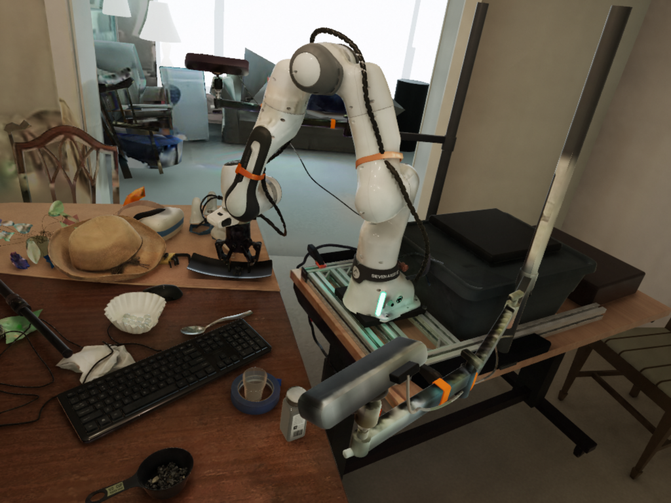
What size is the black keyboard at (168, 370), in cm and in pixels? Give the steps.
Real size ~ 44.4 cm
Opposite edges: (70, 420), (253, 328)
Size in pixels = sqrt((253 - 70)**2 + (420 - 328)**2) = 205 px
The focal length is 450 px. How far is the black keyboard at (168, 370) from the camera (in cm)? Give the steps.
Distance from the camera = focal length * real size / size in pixels = 450 * 44.4 / 205 = 97.5 cm
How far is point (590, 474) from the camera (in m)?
1.879
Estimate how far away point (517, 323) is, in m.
1.127
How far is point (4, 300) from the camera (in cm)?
119.5
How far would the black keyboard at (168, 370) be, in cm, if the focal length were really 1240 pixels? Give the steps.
Distance from the camera = focal length * real size / size in pixels = 1240 * 44.4 / 205 = 268.6 cm
